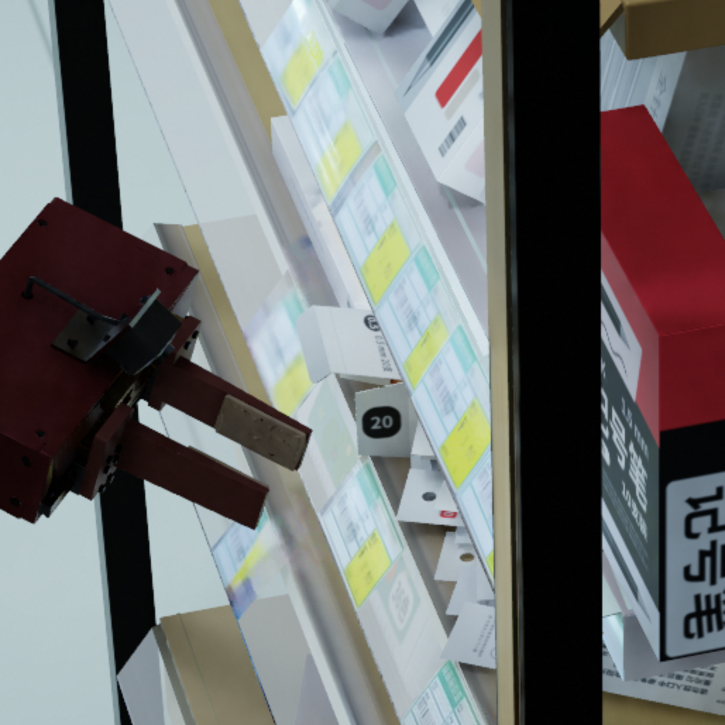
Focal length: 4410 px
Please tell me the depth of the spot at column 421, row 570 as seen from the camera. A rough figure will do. 1.9 m
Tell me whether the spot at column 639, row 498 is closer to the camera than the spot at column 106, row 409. yes
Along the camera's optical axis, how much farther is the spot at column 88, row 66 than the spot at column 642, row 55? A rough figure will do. 1.1 m
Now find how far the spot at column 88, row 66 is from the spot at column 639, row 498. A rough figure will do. 1.0 m
